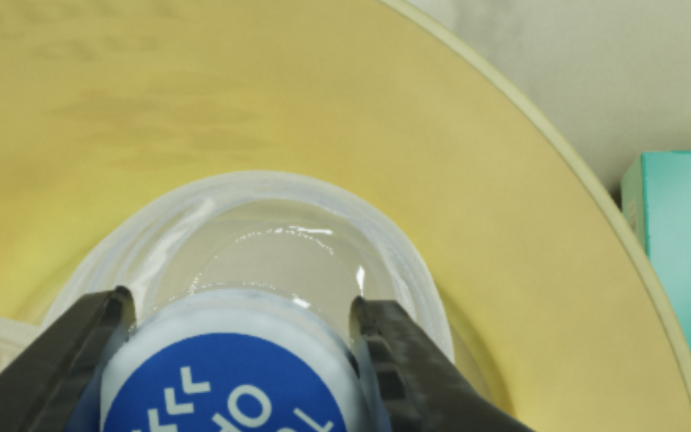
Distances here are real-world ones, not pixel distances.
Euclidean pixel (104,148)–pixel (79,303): 240 millimeters
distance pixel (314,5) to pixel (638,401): 97 millimeters
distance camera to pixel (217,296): 140 millimeters
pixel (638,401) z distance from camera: 252 millimeters
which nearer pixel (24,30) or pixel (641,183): pixel (24,30)
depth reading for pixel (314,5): 242 millimeters
